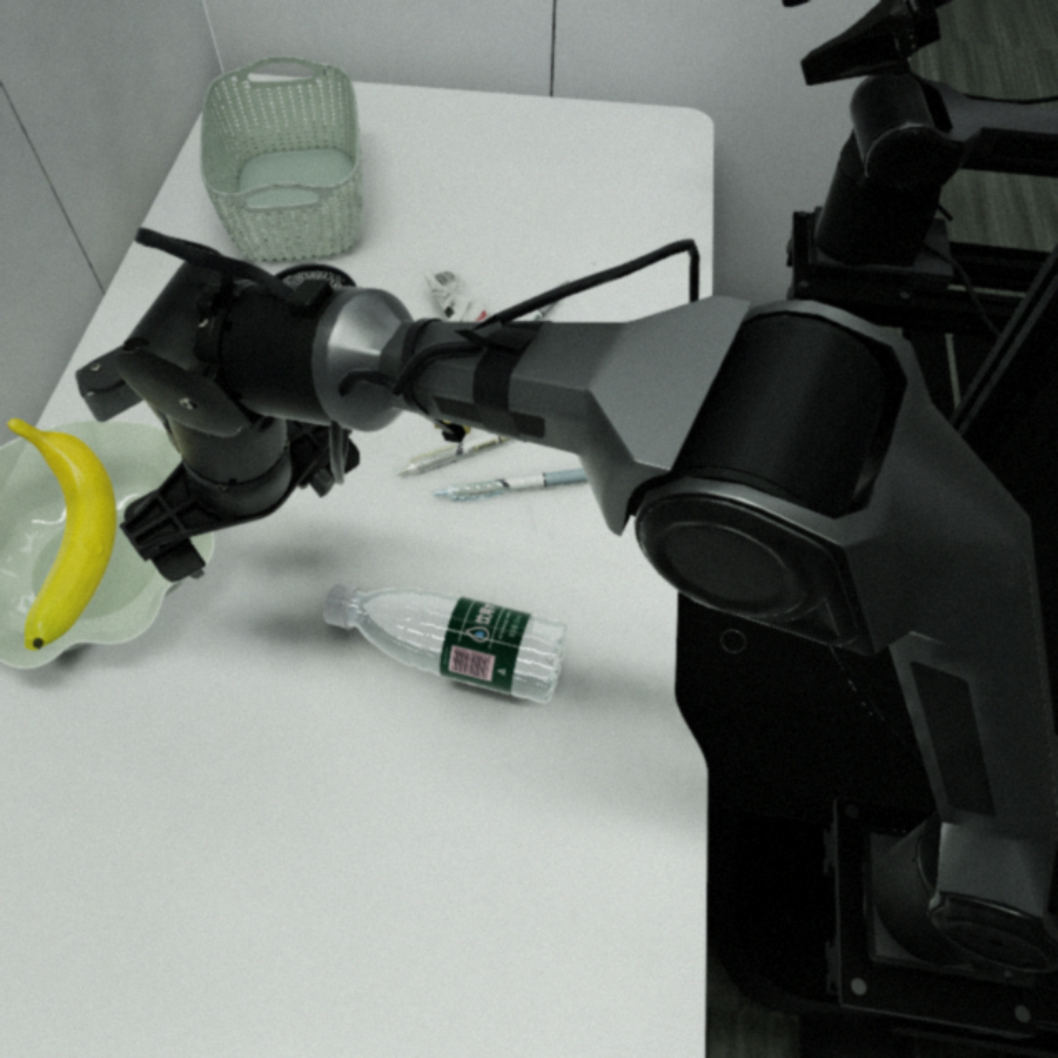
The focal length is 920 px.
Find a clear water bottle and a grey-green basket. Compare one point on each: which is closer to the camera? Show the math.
Clear water bottle: pixel (478, 633), depth: about 64.3 cm
Grey-green basket: pixel (277, 200), depth: about 98.4 cm
Compare the depths: 64.3 < 98.4
Answer: clear water bottle
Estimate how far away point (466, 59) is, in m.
1.088
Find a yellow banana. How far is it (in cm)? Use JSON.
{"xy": [65, 597], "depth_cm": 67.2}
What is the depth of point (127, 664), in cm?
69.2
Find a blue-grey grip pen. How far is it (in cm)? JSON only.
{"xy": [496, 488], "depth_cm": 77.4}
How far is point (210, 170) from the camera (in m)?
0.905
